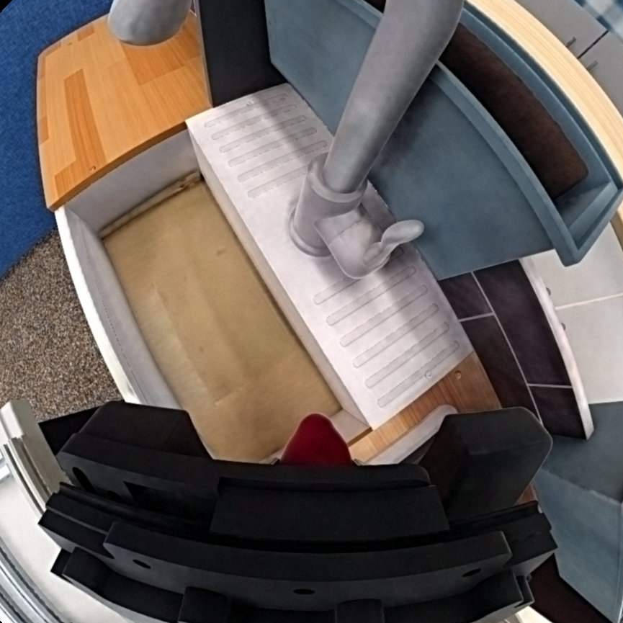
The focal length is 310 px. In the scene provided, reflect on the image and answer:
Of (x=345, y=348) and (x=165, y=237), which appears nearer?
(x=345, y=348)

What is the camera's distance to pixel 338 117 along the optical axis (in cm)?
17.5

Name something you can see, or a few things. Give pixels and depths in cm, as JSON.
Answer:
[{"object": "faucet", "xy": [422, 37], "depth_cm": 6.2}, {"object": "tap lever", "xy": [355, 251], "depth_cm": 17.7}]

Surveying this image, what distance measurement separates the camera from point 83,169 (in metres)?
0.216

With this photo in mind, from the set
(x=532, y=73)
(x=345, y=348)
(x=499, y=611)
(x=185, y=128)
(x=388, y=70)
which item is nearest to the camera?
(x=499, y=611)

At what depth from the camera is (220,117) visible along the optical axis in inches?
9.47

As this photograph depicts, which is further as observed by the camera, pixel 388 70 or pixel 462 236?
pixel 462 236

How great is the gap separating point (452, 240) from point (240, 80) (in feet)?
0.788

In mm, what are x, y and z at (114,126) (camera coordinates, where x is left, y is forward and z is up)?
(203, 226, 188)

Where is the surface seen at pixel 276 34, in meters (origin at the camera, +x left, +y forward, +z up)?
(0.028, 0.160, 0.206)

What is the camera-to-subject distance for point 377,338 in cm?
23.0

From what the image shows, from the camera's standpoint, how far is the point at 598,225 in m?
0.082

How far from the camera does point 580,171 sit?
0.321 feet

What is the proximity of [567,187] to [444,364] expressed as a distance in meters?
0.170

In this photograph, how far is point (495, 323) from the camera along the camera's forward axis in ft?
0.649

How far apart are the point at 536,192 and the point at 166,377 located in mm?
333

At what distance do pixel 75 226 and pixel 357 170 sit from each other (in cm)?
27.9

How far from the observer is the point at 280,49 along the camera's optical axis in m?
0.173
